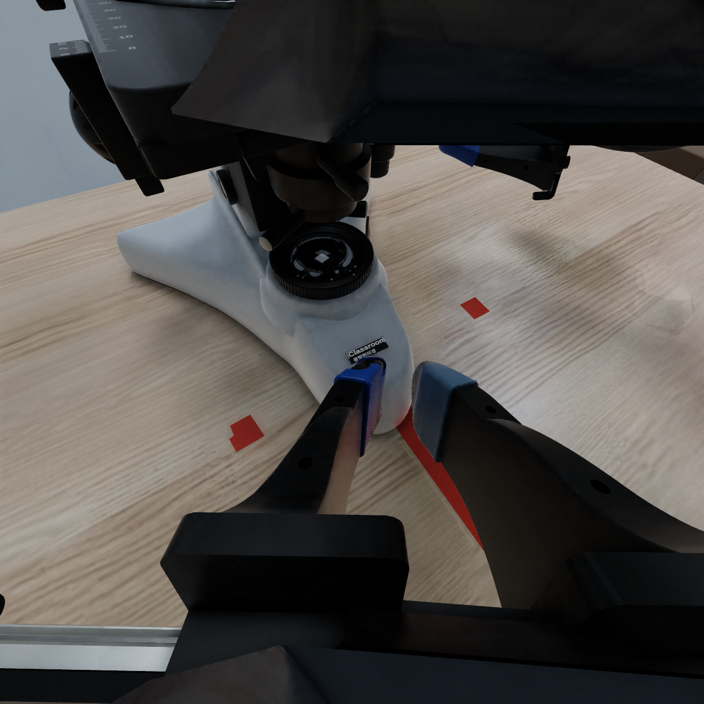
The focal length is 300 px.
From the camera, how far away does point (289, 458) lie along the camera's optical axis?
5.5 centimetres

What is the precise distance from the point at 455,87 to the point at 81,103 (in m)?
0.109

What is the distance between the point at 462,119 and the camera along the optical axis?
21mm

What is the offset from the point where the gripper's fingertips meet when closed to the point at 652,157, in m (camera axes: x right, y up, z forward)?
(0.900, 0.601, 0.799)

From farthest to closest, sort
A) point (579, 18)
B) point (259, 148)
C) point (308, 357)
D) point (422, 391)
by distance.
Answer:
point (308, 357), point (422, 391), point (259, 148), point (579, 18)

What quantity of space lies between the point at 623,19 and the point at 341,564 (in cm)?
4.9

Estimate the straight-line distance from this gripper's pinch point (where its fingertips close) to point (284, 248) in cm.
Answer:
11.3

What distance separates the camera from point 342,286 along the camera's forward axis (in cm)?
17.4

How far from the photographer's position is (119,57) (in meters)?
0.067

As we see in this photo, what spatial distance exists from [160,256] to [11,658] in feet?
0.887

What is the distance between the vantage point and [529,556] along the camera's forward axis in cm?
6.1

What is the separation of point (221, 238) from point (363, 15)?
265mm

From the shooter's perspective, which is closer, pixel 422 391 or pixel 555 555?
pixel 555 555

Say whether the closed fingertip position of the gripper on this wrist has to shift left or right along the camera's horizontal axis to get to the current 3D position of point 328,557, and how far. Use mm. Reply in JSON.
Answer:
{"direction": "left", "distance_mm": 18}

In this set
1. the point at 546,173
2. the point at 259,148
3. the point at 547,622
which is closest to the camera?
the point at 547,622

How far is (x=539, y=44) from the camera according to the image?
1.7cm

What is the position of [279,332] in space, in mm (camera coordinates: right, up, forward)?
(-51, 14, 214)

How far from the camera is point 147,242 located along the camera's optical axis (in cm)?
25.8

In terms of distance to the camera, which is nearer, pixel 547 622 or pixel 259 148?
pixel 547 622

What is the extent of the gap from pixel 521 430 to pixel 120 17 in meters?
0.152

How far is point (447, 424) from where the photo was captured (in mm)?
92

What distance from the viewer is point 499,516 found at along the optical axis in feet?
0.232

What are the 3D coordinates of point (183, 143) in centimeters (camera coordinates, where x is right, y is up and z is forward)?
(-3.7, 4.6, 6.7)

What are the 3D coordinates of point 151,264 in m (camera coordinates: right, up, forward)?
(-0.177, 0.077, 0.267)

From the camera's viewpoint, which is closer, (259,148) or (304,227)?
(259,148)

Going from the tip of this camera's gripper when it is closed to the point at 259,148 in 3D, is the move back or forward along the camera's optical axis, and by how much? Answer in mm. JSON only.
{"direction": "back", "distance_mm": 49}

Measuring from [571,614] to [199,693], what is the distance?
0.135 ft
